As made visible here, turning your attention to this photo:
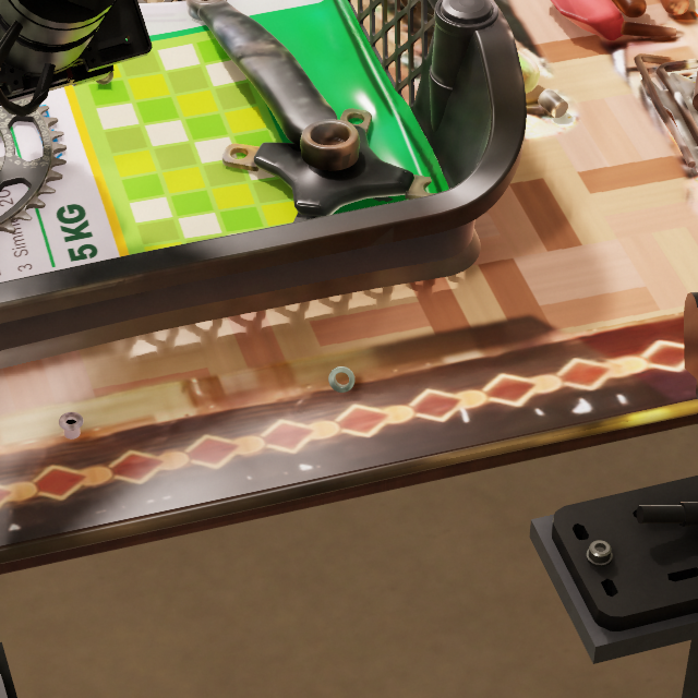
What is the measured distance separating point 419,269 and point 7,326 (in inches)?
8.38

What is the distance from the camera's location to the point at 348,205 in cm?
128.0

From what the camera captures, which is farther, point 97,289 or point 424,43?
point 424,43

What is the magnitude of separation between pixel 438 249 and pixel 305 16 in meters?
0.23

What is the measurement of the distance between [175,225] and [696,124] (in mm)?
296

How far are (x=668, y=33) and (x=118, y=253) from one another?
1.210ft

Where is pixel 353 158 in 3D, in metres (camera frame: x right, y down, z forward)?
(0.003, -0.100, 1.282)

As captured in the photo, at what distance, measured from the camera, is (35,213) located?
1.27 m

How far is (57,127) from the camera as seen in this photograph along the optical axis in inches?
52.19

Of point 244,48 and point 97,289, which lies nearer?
point 97,289

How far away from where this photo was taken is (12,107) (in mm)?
1134

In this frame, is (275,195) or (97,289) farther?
(275,195)

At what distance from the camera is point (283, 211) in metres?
1.27

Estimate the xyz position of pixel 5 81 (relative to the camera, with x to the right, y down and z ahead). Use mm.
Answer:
(-167, -131, 1186)

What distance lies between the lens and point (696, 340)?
1.05 metres

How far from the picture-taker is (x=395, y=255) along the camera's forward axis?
1.23 m

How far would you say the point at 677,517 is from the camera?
110.2cm
